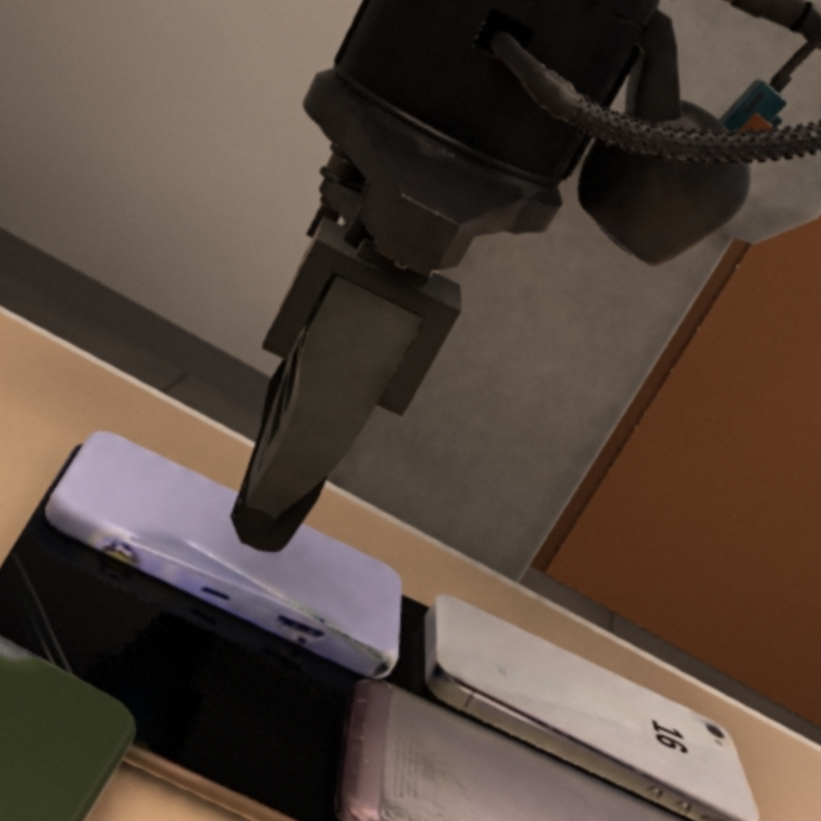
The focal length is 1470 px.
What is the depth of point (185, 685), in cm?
38.9
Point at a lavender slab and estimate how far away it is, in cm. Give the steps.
Pixel: (122, 485)
Endpoints: (65, 472), (400, 631)
Size in pixels = sqrt((400 - 65)^2 + (631 - 472)^2) = 371 px
Physical size ≈ 11.3 cm
Depth = focal length * physical size / size in pixels = 1470 * 11.3 / 371 = 44.8 cm
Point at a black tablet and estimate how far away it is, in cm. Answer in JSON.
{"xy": [249, 759], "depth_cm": 37.3}
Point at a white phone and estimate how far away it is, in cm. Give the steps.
Pixel: (573, 727)
Endpoints: (425, 638), (751, 794)
Size in pixels = sqrt((751 - 425)^2 + (794 - 638)^2) = 361 px
Physical size ≈ 11.5 cm
Depth = focal length * physical size / size in pixels = 1470 * 11.5 / 361 = 46.8 cm
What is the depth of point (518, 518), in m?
0.650
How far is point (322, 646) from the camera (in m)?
0.433
